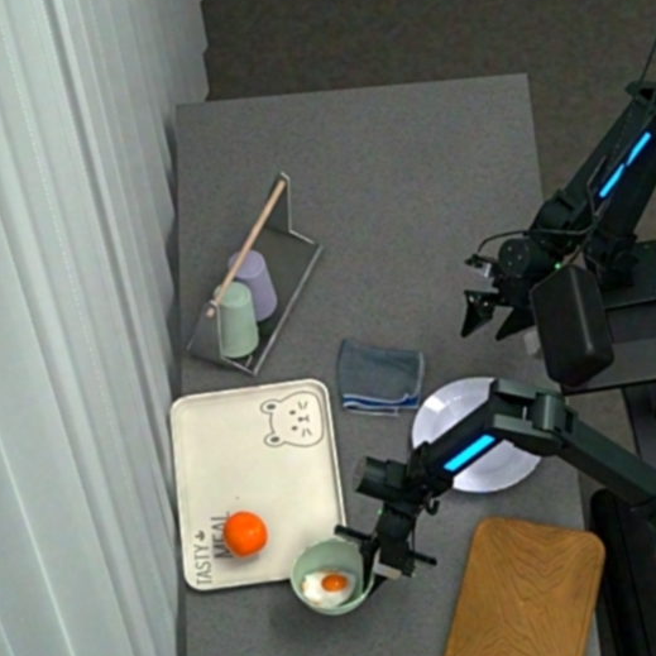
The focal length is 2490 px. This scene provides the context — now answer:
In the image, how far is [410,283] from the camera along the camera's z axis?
440.0 centimetres

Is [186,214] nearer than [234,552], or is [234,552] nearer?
[234,552]

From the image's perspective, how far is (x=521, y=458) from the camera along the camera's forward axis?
414.6 centimetres

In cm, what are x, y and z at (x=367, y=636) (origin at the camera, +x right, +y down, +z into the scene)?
(6.3, 49.6, 400.8)

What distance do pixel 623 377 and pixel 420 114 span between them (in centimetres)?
87.7

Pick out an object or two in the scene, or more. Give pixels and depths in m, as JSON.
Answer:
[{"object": "orange", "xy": [239, 525], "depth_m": 4.059}, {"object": "fried egg", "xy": [319, 584], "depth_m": 3.994}, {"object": "brown wooden board", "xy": [528, 565], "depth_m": 4.040}, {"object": "bowl", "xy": [321, 558], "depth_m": 4.014}, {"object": "cup rack", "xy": [288, 264], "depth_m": 4.427}]

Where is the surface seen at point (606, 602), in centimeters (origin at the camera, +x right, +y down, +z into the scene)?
(53.1, 52.4, 476.2)

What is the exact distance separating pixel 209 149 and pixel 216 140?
0.024 metres

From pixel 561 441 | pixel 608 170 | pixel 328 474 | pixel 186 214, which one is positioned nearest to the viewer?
pixel 561 441

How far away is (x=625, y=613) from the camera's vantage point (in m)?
4.621

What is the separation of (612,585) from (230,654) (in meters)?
0.953

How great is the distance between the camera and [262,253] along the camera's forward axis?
14.587 feet

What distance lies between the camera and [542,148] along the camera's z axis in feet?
18.278

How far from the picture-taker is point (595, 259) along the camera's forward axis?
4100mm

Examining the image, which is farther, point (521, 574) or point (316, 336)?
point (316, 336)

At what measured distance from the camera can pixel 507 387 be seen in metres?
3.687

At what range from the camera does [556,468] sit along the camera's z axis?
4160mm

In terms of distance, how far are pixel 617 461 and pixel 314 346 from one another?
2.527 feet
